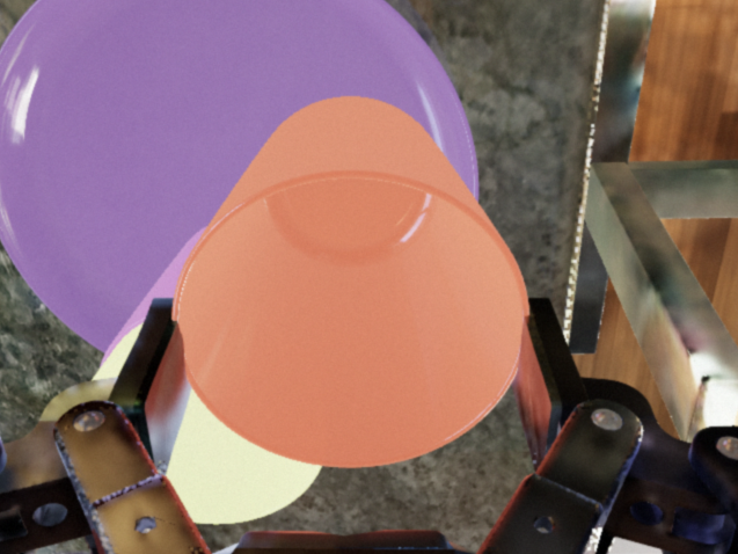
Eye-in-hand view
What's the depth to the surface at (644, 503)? 13 centimeters.
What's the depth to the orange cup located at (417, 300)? 22 centimeters.
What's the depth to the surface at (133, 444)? 12 centimeters.
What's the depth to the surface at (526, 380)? 16 centimeters.
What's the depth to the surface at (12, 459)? 13 centimeters.
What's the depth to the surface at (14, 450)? 13 centimeters.
